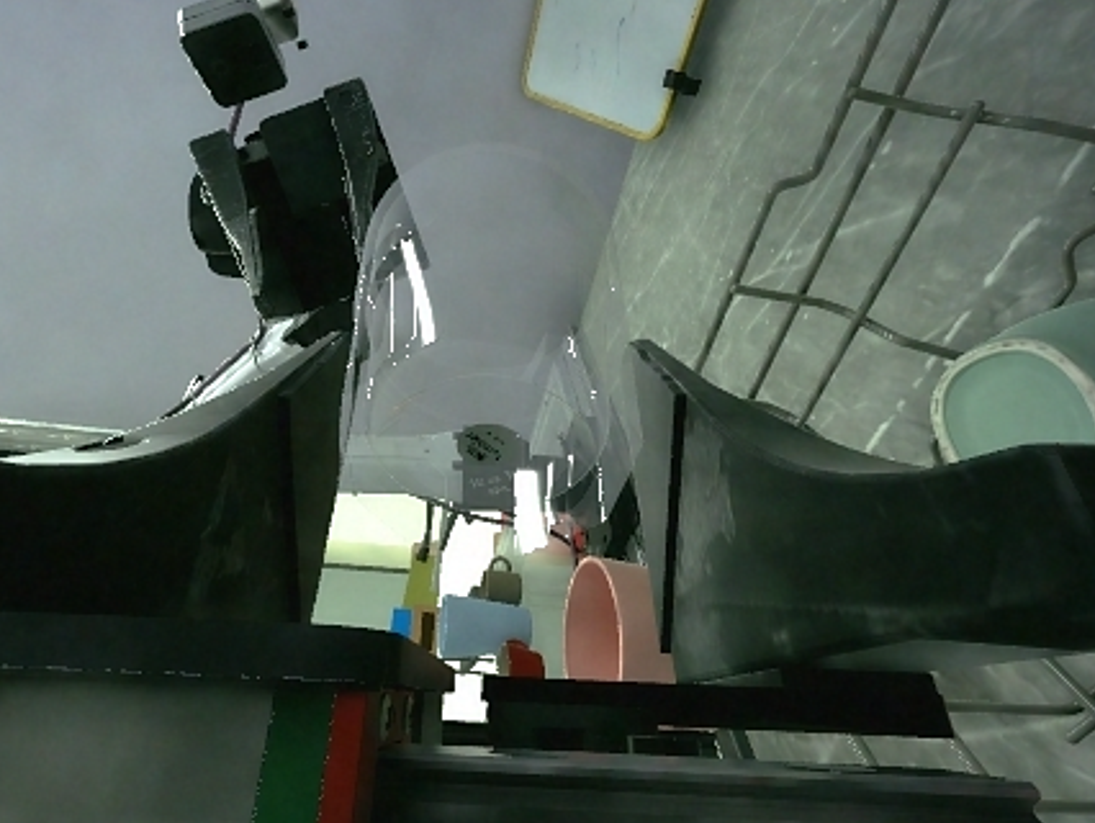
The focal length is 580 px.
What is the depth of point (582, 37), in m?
0.607
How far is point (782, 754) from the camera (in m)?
0.336
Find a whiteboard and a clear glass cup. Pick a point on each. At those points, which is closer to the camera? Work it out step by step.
Whiteboard: at (618, 34), depth ≈ 57.2 cm
Clear glass cup: at (445, 402), depth ≈ 12.1 cm
Comparison: 12.1 < 57.2
Closer to the camera: clear glass cup
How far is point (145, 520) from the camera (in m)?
0.072
